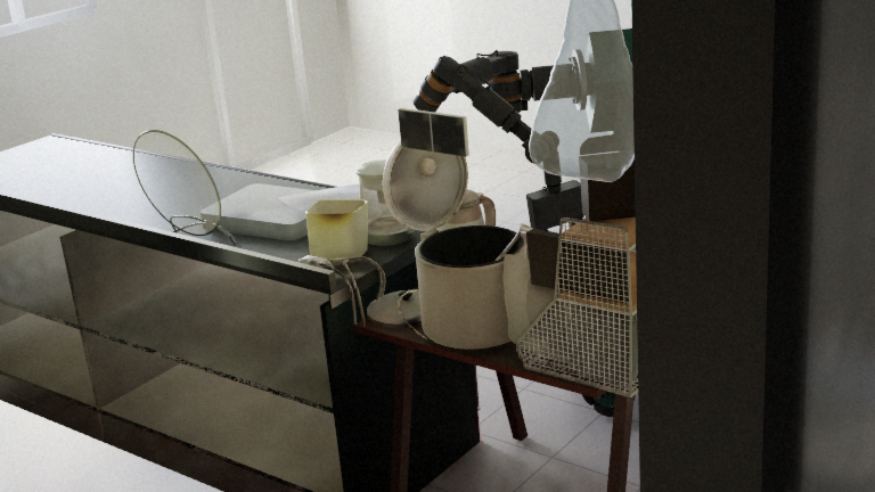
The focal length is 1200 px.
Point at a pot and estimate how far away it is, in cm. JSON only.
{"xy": [490, 239], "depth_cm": 290.1}
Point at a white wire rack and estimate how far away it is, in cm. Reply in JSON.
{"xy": [612, 237], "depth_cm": 243.5}
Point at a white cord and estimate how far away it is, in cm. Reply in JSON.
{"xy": [322, 261], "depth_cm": 301.3}
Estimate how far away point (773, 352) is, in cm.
228.2
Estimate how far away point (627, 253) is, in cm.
239.4
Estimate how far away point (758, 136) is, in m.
2.10
